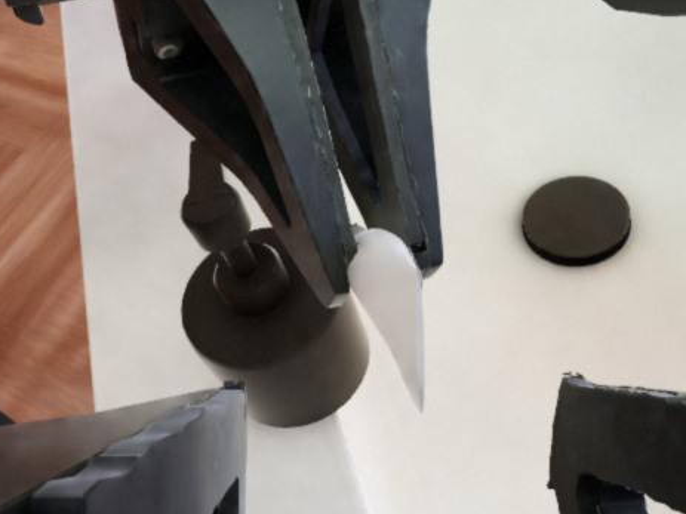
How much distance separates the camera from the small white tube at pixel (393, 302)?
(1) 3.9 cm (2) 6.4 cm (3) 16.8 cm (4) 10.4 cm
(4) 10.4 cm

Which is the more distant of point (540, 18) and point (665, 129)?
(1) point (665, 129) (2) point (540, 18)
(2) point (540, 18)

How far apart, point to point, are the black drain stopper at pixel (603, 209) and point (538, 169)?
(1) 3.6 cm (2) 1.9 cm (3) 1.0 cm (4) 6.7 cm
(4) 6.7 cm

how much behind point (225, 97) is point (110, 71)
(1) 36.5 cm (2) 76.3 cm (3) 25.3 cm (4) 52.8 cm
(1) 36.5 cm

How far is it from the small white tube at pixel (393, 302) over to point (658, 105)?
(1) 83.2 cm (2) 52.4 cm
(2) 52.4 cm

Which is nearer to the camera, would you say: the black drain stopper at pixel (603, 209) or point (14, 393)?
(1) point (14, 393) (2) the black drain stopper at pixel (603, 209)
(2) the black drain stopper at pixel (603, 209)

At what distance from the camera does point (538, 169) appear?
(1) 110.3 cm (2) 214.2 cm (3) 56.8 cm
(3) 56.8 cm

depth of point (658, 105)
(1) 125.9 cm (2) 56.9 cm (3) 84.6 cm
(2) 56.9 cm

